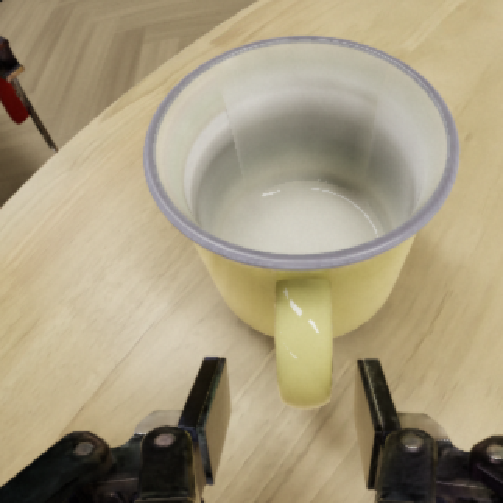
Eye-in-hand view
Before grasping, in my camera's picture, do I need to go up or down to point straight at the surface at x=301, y=119?
A. up B. down
Answer:
A
How far must the end effector travel sideways and vertically to aim directly at the yellow cup at x=329, y=126?
A. right: 1.5 cm, up: 7.9 cm B. right: 1.5 cm, down: 7.9 cm
Answer:
A
Fingertips to the surface at x=232, y=209: how far?
A. 6.4 cm B. 9.3 cm C. 4.5 cm
Answer:
B
The yellow cup at x=329, y=126 — how far ahead of the fingertips along the approach axis?
A. 6.8 cm B. 9.7 cm C. 4.7 cm
Answer:
A
how much do we translate the arm in the plane at right angles to the fingers to target the surface at x=162, y=109
A. left: 4.2 cm, up: 8.6 cm B. left: 4.2 cm, down: 8.6 cm C. right: 4.2 cm, up: 8.6 cm D. right: 4.2 cm, down: 8.6 cm
Answer:
A
How far away from the viewer does the surface at x=162, y=109 sit?
A. 12.9 cm B. 22.9 cm C. 7.3 cm
Answer:
A
How far forward must the end effector still travel before its fingertips draw level with the surface at x=301, y=119?
A. 1.6 cm B. 6.7 cm C. 4.2 cm D. 2.6 cm
Answer:
B
